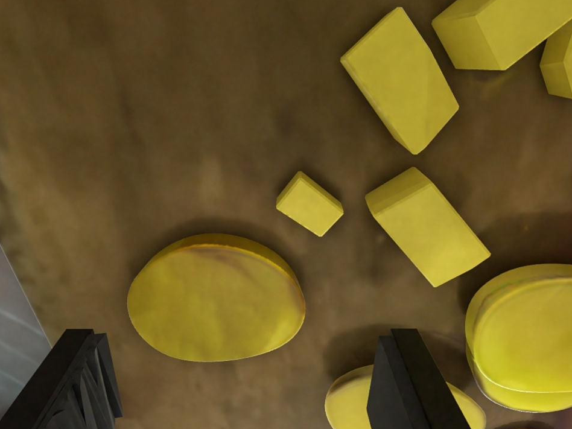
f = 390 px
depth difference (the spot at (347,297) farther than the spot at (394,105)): 4.3 cm
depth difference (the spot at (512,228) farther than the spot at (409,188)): 2.5 cm
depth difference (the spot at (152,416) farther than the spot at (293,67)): 5.4 cm
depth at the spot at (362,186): 11.6 cm
